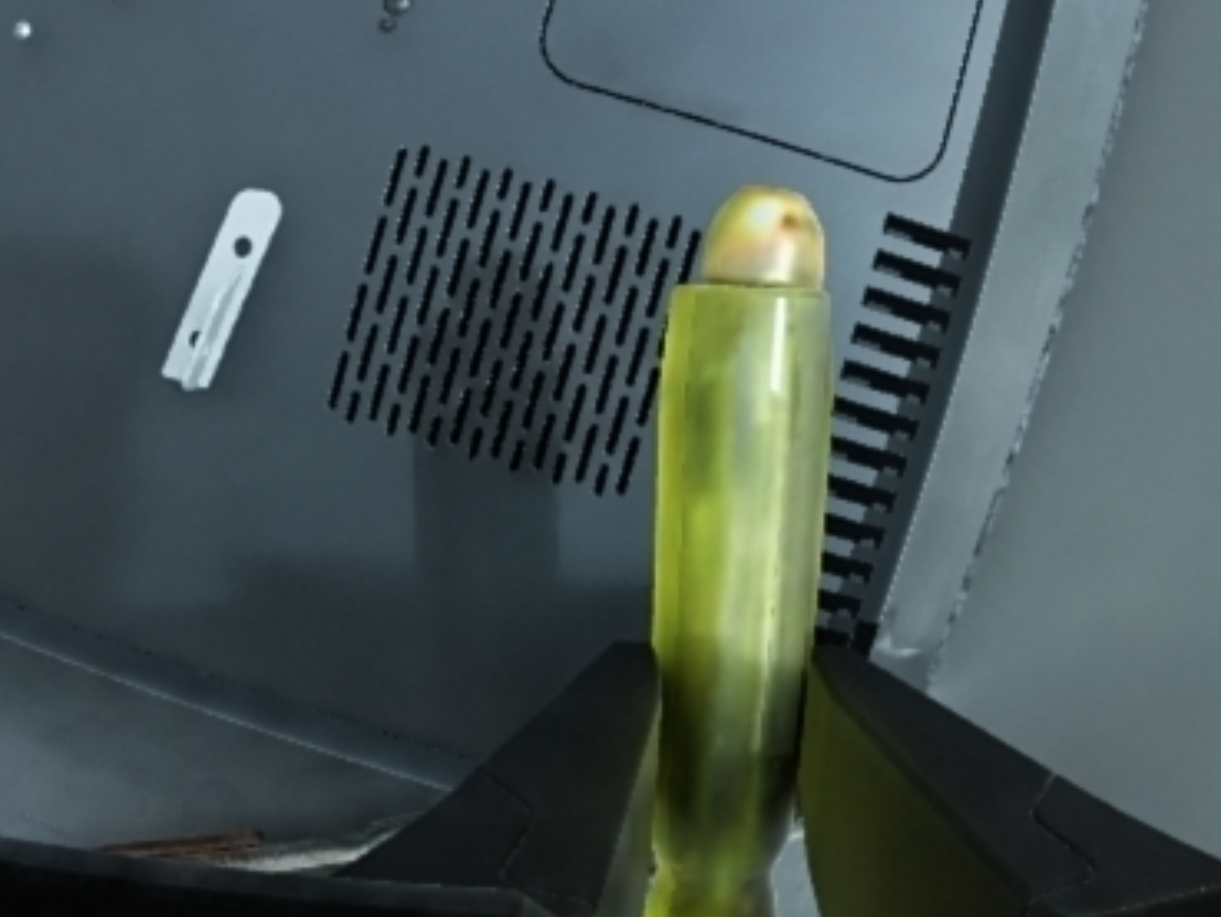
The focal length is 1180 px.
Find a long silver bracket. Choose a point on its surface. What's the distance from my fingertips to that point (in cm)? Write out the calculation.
Where the fingertips would meet: at (712, 696), depth ≈ 11.1 cm
Long silver bracket: at (210, 299), depth ≈ 14.3 cm
Ahead = object depth - fingertip depth = 14.3 - 11.1 = 3.2 cm
Right of the fingertips ≈ -5.9 cm
Down from the fingertips ≈ -4.2 cm
Straight-line distance = √(ahead² + right² + down²) = √(3.2² + (-5.9)² + (-4.2)²) = 7.9 cm
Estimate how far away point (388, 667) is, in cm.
14.8
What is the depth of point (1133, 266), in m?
0.180
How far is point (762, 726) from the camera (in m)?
0.099
